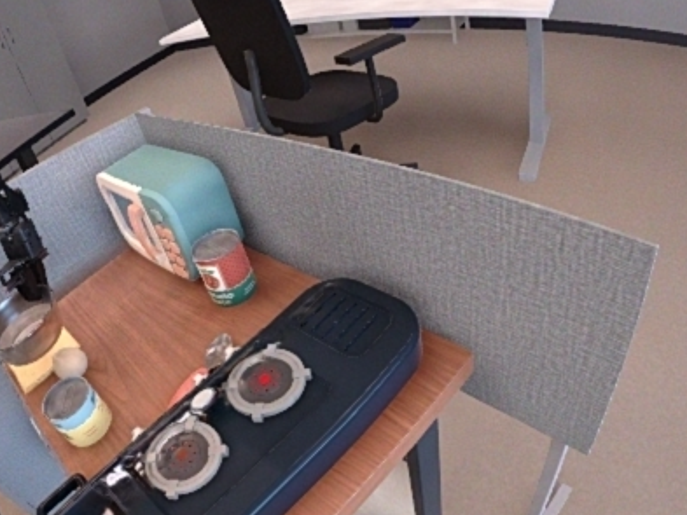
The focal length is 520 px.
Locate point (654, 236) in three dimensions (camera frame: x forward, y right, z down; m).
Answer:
(1.646, 1.131, -0.092)

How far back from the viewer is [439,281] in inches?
20.57

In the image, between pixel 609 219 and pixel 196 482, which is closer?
pixel 196 482

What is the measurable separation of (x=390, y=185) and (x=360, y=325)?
152 millimetres

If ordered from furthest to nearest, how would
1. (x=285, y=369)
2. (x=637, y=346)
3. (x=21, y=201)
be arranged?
1. (x=637, y=346)
2. (x=21, y=201)
3. (x=285, y=369)

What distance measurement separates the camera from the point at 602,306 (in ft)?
1.281

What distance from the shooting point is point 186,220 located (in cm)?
65.2

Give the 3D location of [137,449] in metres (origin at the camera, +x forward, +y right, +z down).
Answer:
(0.458, -0.204, 0.190)

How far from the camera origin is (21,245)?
547 millimetres

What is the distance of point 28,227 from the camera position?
0.552 meters

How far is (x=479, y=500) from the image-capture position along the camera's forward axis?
107.8 centimetres

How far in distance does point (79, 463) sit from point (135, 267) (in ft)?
1.174

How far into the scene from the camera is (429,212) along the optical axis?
473 millimetres

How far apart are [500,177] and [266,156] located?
168.8 centimetres

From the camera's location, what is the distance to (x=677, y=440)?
106.3 centimetres

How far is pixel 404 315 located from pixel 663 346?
1.167 metres

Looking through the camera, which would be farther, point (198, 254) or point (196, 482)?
point (198, 254)
